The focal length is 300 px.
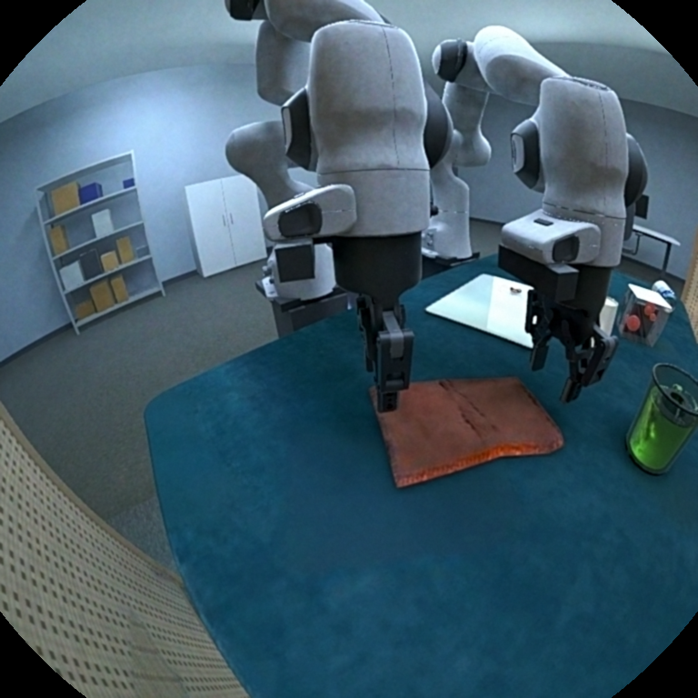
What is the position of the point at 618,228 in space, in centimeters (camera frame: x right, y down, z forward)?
(23.5, -10.5, 17.2)

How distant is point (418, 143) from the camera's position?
0.573 feet

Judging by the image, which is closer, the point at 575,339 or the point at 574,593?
the point at 574,593

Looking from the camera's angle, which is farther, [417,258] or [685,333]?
[685,333]

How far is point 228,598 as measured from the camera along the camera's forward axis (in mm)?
169

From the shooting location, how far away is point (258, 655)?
0.129m

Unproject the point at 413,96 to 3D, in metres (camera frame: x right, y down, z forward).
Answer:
(0.044, -0.170, 0.149)

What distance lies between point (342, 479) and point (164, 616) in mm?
607

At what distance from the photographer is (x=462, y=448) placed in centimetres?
27.5

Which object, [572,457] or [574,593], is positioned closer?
[574,593]

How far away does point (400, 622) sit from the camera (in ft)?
0.501

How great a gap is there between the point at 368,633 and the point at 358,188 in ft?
1.023

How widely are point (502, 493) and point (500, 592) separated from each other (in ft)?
0.322

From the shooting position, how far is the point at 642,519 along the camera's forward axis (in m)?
0.162

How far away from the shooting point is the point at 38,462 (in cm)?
31.3

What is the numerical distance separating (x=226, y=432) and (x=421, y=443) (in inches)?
8.88

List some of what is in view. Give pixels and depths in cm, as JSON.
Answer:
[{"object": "translucent box", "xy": [639, 303], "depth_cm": 37.4}, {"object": "reddish-brown pouch", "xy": [442, 413], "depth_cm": 31.8}, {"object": "whiteboard", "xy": [480, 295], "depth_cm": 60.5}]

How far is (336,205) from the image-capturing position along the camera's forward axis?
0.186 m
